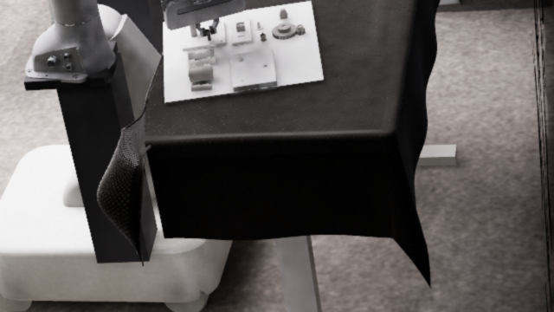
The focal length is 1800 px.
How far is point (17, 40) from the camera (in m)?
6.24
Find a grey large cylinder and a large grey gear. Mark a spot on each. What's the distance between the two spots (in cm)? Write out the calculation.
Grey large cylinder: at (202, 74), depth ≈ 432.8 cm
Large grey gear: at (282, 34), depth ≈ 446.1 cm
Offset in the image plane ≈ 21.9 cm
Depth offset = 446.1 − 432.8 = 13.3 cm
Total distance = √(offset in the image plane² + depth offset²) = √(21.9² + 13.3²) = 25.6 cm
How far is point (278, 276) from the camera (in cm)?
497.4
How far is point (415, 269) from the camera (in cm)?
492.1
